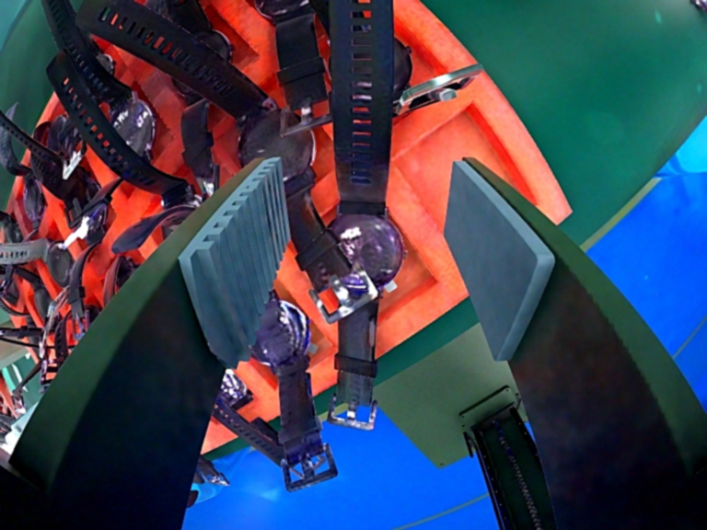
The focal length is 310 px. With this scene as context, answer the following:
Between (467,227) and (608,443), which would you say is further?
(467,227)

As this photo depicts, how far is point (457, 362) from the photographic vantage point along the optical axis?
2.471ft

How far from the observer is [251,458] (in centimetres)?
123.6

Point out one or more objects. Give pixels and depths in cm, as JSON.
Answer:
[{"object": "black watch", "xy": [365, 206], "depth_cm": 15.1}]

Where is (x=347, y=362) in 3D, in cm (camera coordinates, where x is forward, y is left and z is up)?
(16.1, 0.3, -5.3)

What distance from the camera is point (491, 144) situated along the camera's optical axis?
0.152 m

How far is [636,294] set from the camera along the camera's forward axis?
916 millimetres

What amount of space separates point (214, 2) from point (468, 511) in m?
2.057

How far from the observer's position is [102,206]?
11.5cm

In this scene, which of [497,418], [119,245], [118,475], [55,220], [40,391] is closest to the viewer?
[118,475]

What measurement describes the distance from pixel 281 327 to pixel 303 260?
0.051 meters

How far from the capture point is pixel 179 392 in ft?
0.110

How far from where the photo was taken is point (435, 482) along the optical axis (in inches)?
47.15

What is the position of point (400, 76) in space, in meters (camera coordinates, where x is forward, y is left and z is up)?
(0.137, -0.024, 0.097)

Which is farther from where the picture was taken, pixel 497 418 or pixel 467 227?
pixel 497 418

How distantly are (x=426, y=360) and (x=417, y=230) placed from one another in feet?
2.222

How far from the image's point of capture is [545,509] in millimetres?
416

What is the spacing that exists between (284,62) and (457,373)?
2.653 ft
